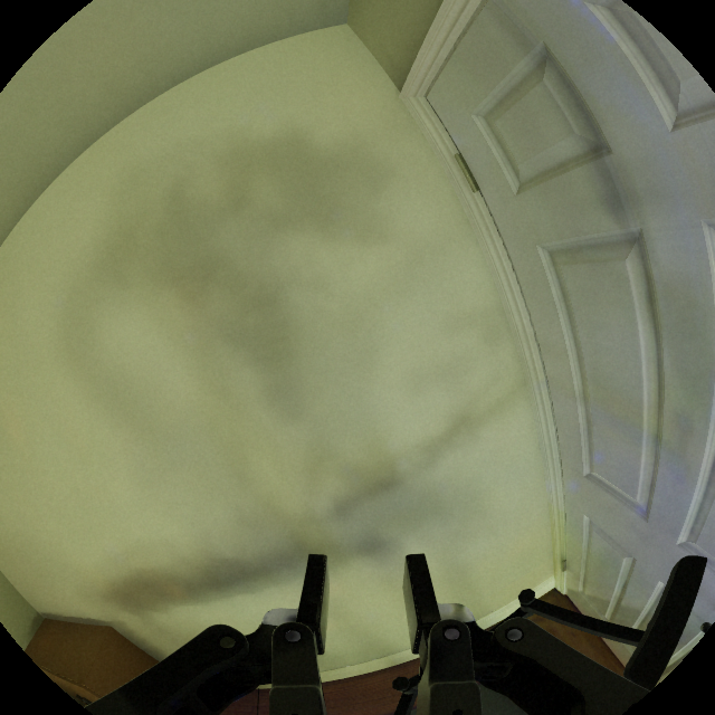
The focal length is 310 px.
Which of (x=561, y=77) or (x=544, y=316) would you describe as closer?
(x=561, y=77)

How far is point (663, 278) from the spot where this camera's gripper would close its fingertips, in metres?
0.474

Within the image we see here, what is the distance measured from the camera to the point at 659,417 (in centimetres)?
33.7

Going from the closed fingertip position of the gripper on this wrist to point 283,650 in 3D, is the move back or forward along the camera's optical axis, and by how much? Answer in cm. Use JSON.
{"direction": "back", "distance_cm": 5.2}

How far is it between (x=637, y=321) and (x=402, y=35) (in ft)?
2.445

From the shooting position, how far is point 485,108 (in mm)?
398

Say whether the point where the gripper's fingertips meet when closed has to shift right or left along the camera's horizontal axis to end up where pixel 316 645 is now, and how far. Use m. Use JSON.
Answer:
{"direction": "left", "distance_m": 0.017}

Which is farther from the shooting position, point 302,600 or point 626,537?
point 626,537

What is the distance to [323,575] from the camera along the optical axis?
91mm

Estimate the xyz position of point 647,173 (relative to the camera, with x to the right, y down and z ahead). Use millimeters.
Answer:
(352, -223, 202)

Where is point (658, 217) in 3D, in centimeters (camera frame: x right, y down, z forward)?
(37.6, -17.5, 21.9)

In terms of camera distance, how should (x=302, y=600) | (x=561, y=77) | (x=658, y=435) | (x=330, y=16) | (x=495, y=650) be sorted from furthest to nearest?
(x=330, y=16)
(x=658, y=435)
(x=561, y=77)
(x=302, y=600)
(x=495, y=650)

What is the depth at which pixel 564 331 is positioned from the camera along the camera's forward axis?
1.747 ft

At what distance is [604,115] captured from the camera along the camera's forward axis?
0.206 meters

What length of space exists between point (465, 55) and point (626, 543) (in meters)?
1.144

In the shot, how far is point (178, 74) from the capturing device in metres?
0.462

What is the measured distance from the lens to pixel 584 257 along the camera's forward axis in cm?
39.5

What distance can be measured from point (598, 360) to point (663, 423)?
0.595ft

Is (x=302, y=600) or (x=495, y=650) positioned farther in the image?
(x=302, y=600)

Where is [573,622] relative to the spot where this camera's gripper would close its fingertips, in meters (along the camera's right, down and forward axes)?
(0.315, 0.302, 0.140)

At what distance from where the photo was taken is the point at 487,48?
0.918 feet

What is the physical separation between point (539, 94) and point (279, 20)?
2.296 feet

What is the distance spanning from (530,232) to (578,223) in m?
0.130

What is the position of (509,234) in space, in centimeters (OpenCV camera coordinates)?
(32.2, -26.0, 55.6)

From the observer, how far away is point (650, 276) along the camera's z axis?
278 millimetres

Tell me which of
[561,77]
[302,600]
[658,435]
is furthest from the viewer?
[658,435]

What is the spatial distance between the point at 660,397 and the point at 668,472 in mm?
155
